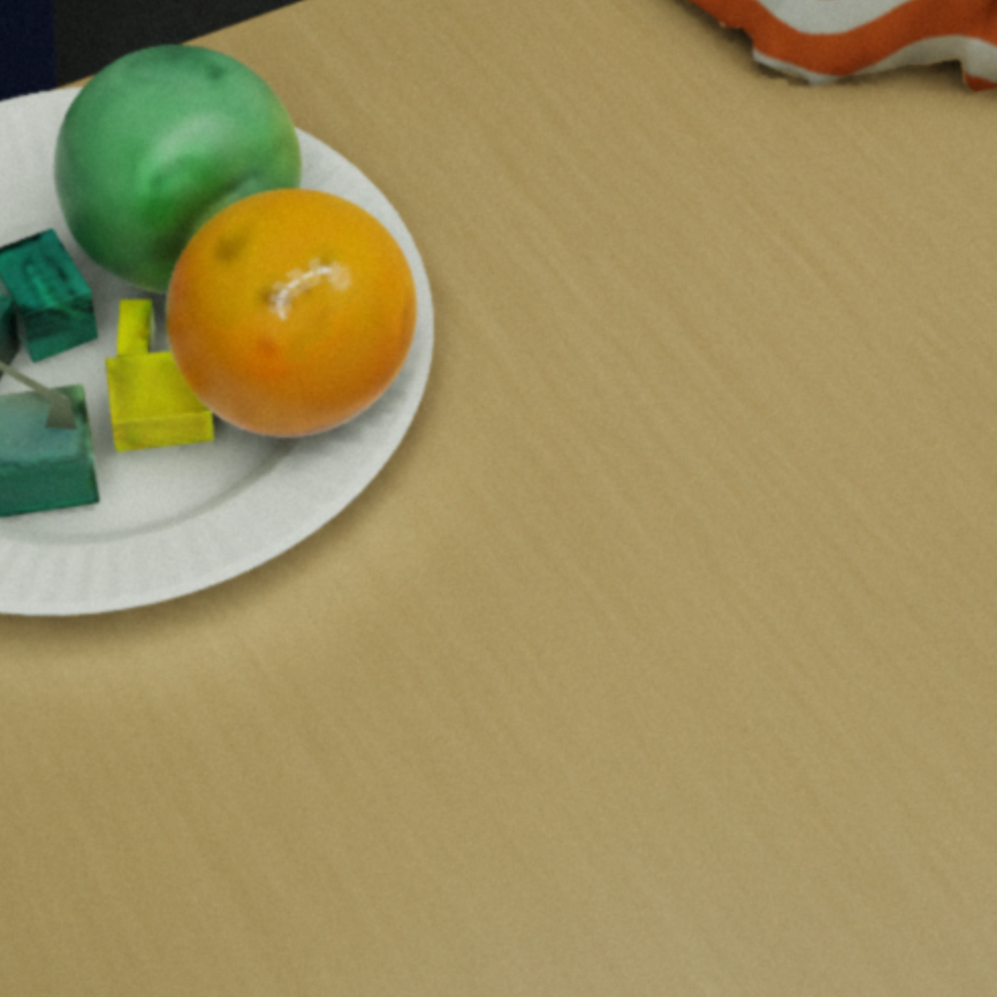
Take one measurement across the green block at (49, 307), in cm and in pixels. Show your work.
Real size ≈ 4.0 cm
Endpoints: (22, 239), (66, 350)
Apparent size = √((66 - 22)² + (350 - 239)²) = 119 px
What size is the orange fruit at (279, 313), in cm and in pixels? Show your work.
Real size ≈ 7.8 cm
Endpoints: (166, 313), (416, 313)
Apparent size = 416 - 166 = 250 px
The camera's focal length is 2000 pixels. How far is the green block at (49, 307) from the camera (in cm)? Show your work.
Distance = focal length · real size / apparent size = 2000 · 4.0 / 119 = 67.2 cm
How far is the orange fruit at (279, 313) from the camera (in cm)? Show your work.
Distance = focal length · real size / apparent size = 2000 · 7.8 / 250 = 62.4 cm
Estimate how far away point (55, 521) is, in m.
0.641
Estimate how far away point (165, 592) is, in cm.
60.2
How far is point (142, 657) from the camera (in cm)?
61.3
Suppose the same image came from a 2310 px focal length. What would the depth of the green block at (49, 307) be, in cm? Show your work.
Distance = focal length · real size / apparent size = 2310 · 4.0 / 119 = 77.6 cm
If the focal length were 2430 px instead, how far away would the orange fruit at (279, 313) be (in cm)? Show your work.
Distance = focal length · real size / apparent size = 2430 · 7.8 / 250 = 75.8 cm
